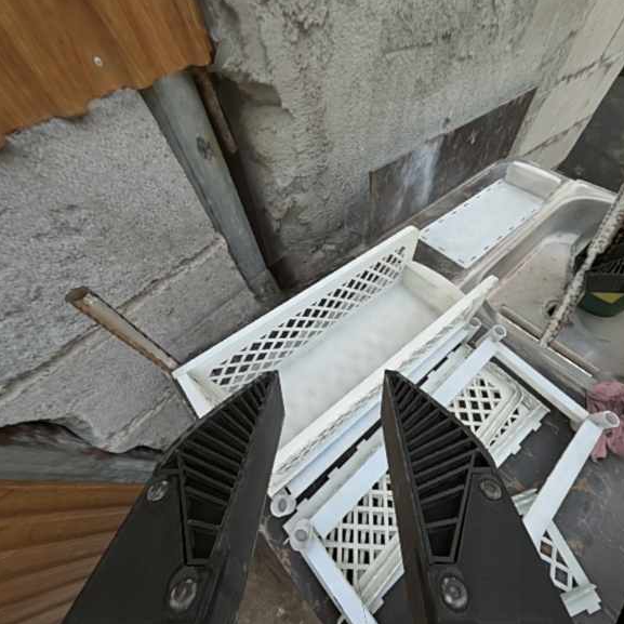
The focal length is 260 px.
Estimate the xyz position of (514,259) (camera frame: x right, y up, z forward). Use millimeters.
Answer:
(511, 124, 603)

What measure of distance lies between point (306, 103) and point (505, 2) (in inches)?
17.77

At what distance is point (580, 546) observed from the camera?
237 millimetres

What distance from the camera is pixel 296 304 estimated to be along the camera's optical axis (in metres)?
0.322

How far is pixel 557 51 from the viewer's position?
0.674 m

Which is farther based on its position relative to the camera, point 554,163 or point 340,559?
point 554,163

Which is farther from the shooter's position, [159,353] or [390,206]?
[390,206]

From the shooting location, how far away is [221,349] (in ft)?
0.952

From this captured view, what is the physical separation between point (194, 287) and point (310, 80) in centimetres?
35.0

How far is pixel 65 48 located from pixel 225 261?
10.21 inches

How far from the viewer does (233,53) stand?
36.5cm

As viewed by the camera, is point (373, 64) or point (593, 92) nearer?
point (373, 64)

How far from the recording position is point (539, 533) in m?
0.223

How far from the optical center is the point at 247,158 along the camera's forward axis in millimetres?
467

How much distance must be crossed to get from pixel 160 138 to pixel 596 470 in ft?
2.275

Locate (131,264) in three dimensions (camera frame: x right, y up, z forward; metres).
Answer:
(-0.228, 0.054, 0.385)

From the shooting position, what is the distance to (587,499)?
0.263m
